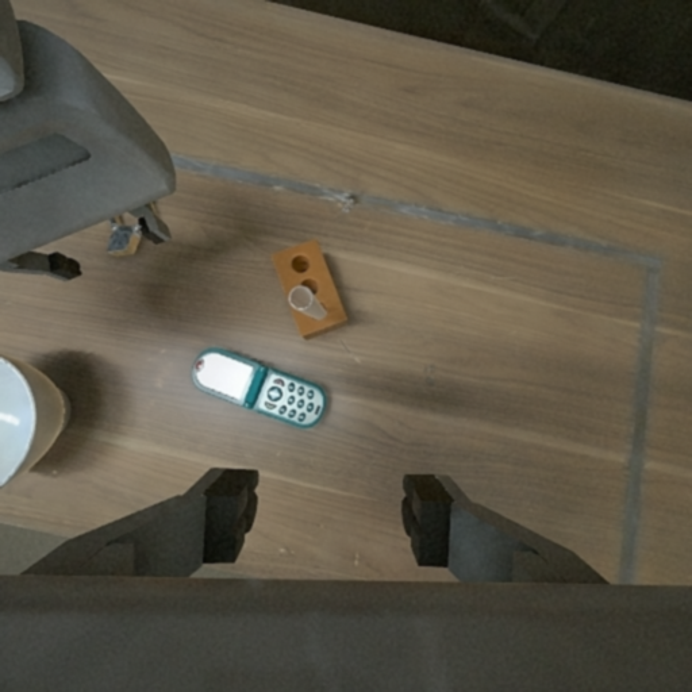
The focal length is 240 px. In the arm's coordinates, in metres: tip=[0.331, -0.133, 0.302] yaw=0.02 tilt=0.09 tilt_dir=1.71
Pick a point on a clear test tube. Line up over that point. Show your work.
Clear test tube: at (312, 300)
Going straight down, the gripper lands at: (336, 403)
Offset right in the image: about -0.018 m
Offset up in the image: about 0.082 m
Image right, in the arm's axes = (cos(yaw), sin(yaw)) = (cos(0.02), sin(0.02)) = (1.000, 0.020)
Image up, in the arm's axes = (-sin(yaw), cos(yaw)) = (-0.020, 1.000)
Move = offset right * image right + offset up * image up = -0.018 * (1.000, 0.020) + 0.082 * (-0.020, 1.000) = (-0.020, 0.082) m
Target = tip + move = (0.331, -0.133) + (-0.020, 0.082) = (0.311, -0.051) m
Distance to move = sqrt((-0.020)^2 + 0.082^2) = 0.084 m
Lined up already (within 0.02 m)? 0.084 >= 0.02, so no
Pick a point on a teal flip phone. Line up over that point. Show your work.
Teal flip phone: at (293, 393)
Going straight down, the gripper lands at: (336, 403)
Offset right in the image: about -0.049 m
Offset up in the image: about 0.010 m
Image right, in the arm's axes = (cos(yaw), sin(yaw)) = (cos(0.02), sin(0.02)) = (1.000, 0.020)
Image up, in the arm's axes = (-sin(yaw), cos(yaw)) = (-0.020, 1.000)
Move = offset right * image right + offset up * image up = -0.049 * (1.000, 0.020) + 0.010 * (-0.020, 1.000) = (-0.049, 0.009) m
Target = tip + move = (0.331, -0.133) + (-0.049, 0.009) = (0.282, -0.124) m
Distance to move = sqrt((-0.049)^2 + 0.009^2) = 0.050 m
Lined up already (within 0.02 m)? 0.050 >= 0.02, so no
